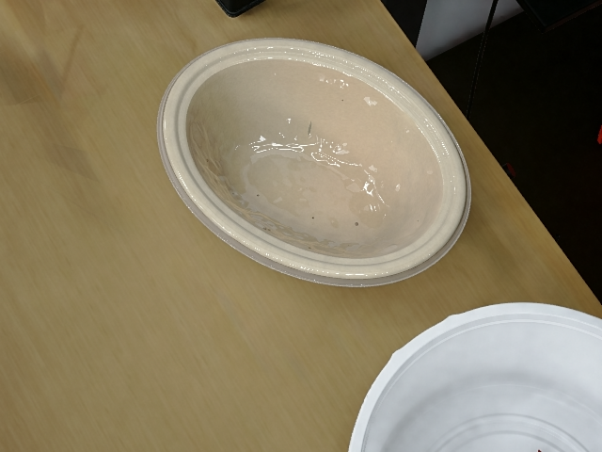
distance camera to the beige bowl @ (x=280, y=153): 1028 mm
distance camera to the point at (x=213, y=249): 1000 mm
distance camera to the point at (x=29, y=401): 948 mm
